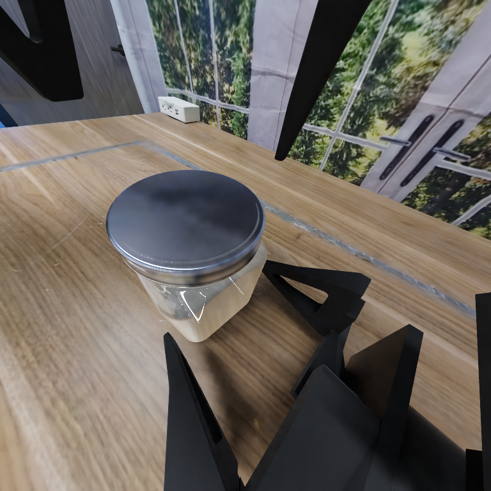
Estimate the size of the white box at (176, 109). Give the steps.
Real span ~ 15.8 cm
Endpoints: (158, 102), (199, 118)
Span in the image = sqrt((199 - 158)**2 + (118 - 102)**2) = 44 px
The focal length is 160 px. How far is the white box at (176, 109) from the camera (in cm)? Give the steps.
Distance from the camera = focal length * real span / span in the image = 160 * 15.8 / 44 = 57.5 cm
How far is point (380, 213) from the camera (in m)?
0.358
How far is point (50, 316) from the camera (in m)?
0.156
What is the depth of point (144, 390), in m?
0.132
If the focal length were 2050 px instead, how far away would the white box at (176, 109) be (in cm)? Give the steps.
Distance from the camera = focal length * real span / span in the image = 2050 * 15.8 / 44 = 736.1 cm
